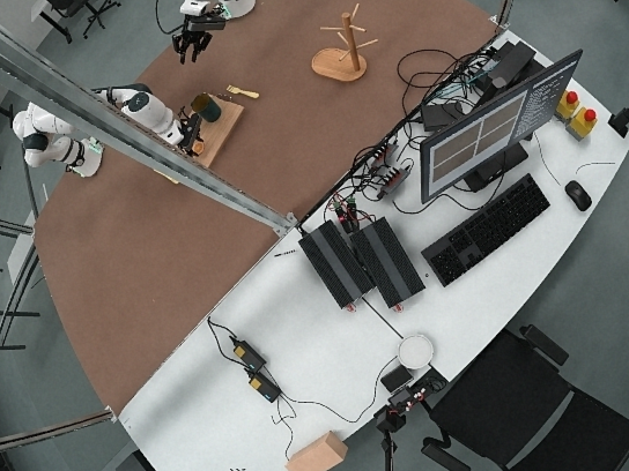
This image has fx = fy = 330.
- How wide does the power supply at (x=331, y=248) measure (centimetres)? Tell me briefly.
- Probably around 12.2 cm.
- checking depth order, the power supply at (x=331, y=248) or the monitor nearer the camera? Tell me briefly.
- Pretty sure it's the monitor.
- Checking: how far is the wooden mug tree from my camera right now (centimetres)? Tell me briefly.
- It's about 114.2 cm away.
